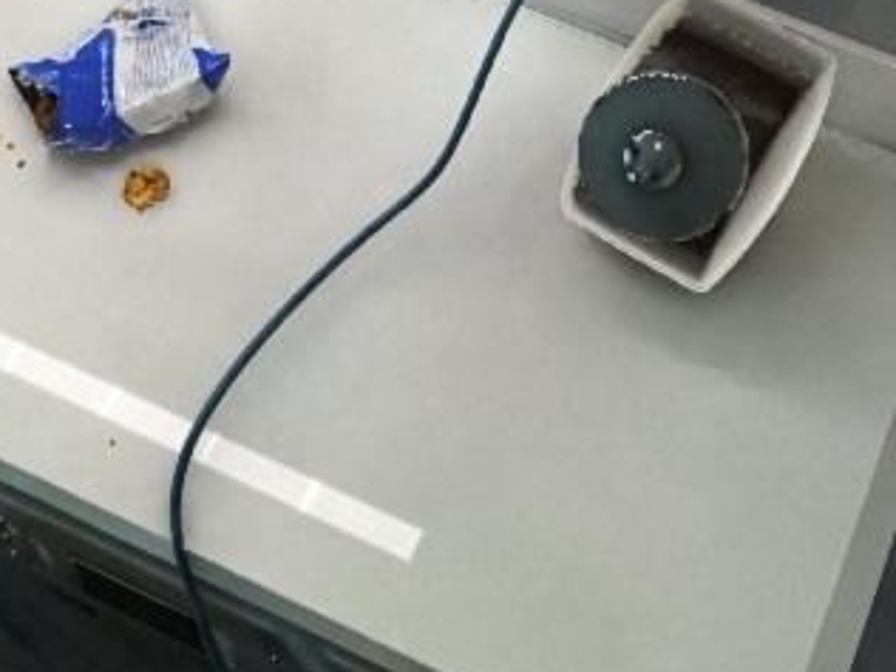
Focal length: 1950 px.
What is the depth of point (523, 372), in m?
1.512
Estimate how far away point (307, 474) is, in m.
1.449
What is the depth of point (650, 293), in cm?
156.3
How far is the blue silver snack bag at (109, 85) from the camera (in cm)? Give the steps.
Physical size ≈ 15.9 cm
Opposite edges: (39, 129), (200, 30)
Apparent size = √((200 − 39)² + (129 − 30)²) = 189 px
Depth = focal length × physical size / apparent size = 1950 × 15.9 / 189 = 164.0 cm
